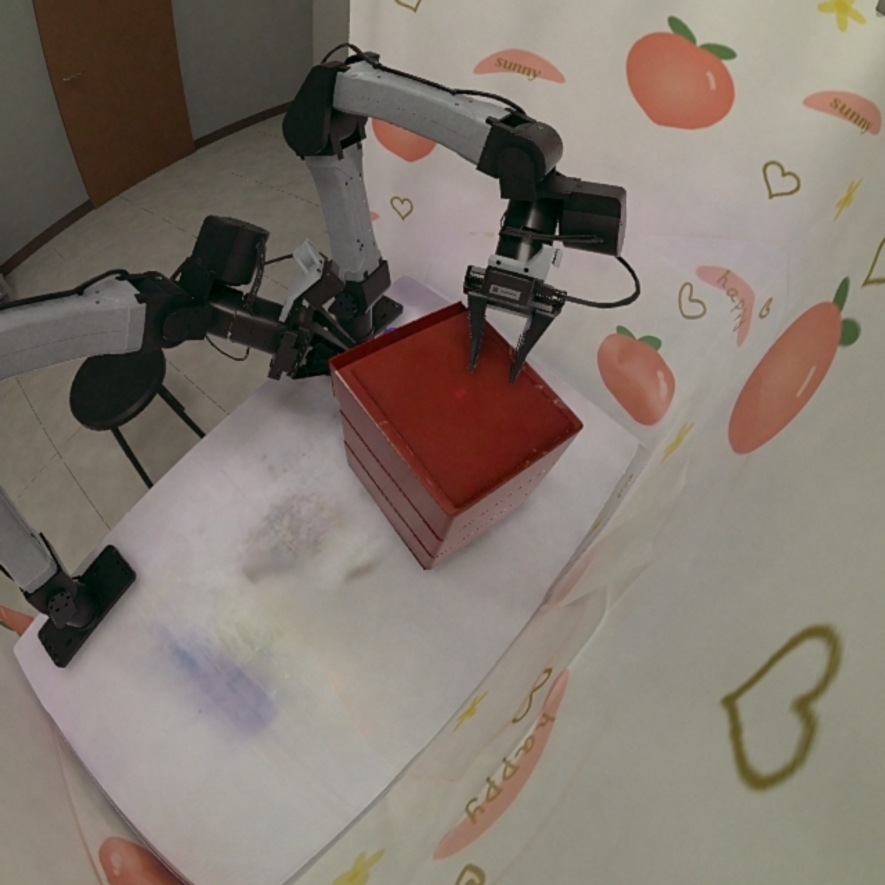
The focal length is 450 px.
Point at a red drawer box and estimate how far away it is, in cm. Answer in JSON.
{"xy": [461, 472], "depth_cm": 40.1}
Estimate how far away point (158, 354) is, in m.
1.024
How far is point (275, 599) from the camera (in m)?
0.523
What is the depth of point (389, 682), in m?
0.490
